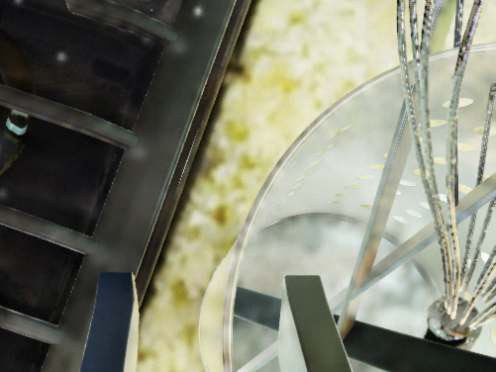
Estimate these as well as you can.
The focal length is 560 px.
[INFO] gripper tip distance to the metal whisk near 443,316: 9 cm
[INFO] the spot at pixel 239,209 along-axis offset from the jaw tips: 16 cm
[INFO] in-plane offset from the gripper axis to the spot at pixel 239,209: right by 2 cm and down by 6 cm
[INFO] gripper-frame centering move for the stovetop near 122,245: left by 3 cm and down by 7 cm
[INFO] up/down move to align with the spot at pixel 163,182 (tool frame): down by 4 cm
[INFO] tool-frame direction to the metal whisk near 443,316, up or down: down
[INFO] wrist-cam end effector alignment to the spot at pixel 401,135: right by 5 cm and up by 3 cm
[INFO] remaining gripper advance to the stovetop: 14 cm
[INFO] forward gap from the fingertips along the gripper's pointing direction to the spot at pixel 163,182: 16 cm
